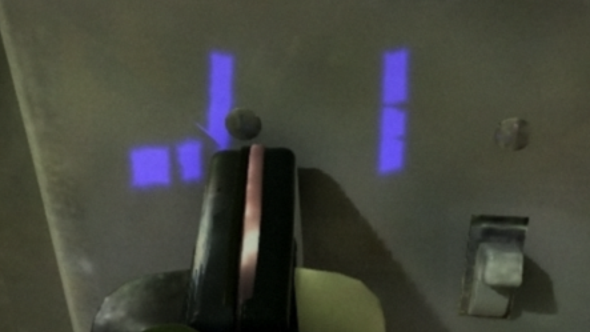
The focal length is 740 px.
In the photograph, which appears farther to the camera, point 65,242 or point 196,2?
point 65,242

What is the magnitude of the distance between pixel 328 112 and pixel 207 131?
0.071ft

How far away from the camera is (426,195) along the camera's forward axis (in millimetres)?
132

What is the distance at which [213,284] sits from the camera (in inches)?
3.92

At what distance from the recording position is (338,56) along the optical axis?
0.118 meters

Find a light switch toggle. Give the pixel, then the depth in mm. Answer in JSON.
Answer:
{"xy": [490, 300], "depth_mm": 138}

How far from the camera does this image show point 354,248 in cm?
14.1

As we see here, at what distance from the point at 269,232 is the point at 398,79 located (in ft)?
0.112

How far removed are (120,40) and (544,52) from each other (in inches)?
2.65

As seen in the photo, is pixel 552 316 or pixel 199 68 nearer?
pixel 199 68

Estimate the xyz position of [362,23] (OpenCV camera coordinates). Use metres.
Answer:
(0.011, -0.022, 0.114)

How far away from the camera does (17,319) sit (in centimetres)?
16.4

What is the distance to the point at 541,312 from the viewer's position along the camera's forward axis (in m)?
0.144

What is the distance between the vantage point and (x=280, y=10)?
0.114 meters

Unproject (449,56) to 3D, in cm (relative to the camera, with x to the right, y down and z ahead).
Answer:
(2.4, -1.7, 11.6)

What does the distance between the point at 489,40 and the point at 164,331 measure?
0.212 feet

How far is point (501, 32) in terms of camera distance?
11.2cm
